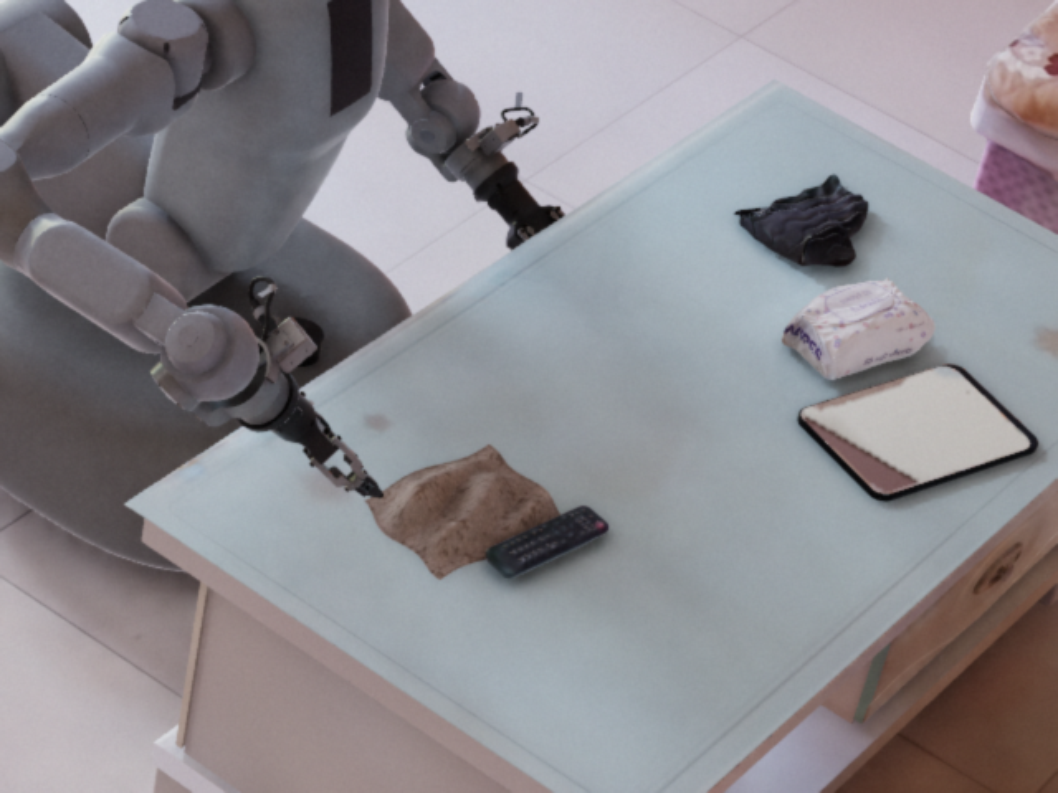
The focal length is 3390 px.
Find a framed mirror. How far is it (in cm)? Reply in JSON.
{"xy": [924, 441], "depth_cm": 398.7}
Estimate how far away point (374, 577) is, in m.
3.650
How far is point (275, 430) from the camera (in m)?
3.497
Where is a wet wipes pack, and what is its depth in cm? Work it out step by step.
Location: (840, 349)
Edges: (791, 347), (920, 306)
Size in pixels = √((920 - 791)² + (347 - 306)²) = 135 px
Physical size ≈ 16.4 cm
Distance = focal length × physical size / size in pixels = 3390 × 16.4 / 135 = 411.8 cm
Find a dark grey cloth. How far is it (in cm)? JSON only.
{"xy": [820, 232], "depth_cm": 424.4}
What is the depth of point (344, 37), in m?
3.907
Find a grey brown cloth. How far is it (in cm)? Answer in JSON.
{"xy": [438, 519], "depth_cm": 372.8}
